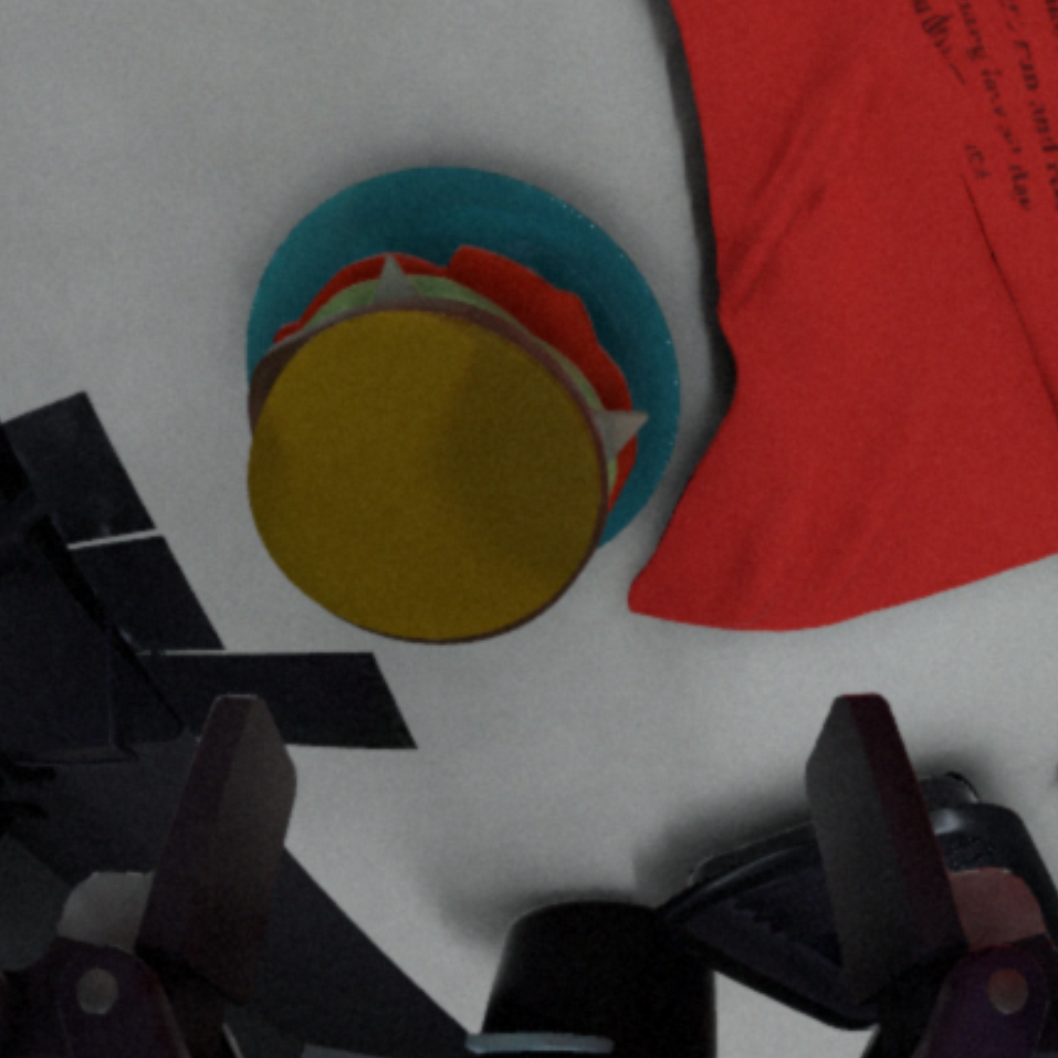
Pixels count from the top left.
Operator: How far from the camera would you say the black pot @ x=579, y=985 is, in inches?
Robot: about 10.2 in
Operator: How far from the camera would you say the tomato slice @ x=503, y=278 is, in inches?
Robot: about 4.9 in
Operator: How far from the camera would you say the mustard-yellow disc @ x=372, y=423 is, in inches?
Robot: about 4.4 in
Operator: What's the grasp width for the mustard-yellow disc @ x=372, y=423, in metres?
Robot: about 0.061 m
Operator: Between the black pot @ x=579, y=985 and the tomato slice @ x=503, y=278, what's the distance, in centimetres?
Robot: about 27.0 cm
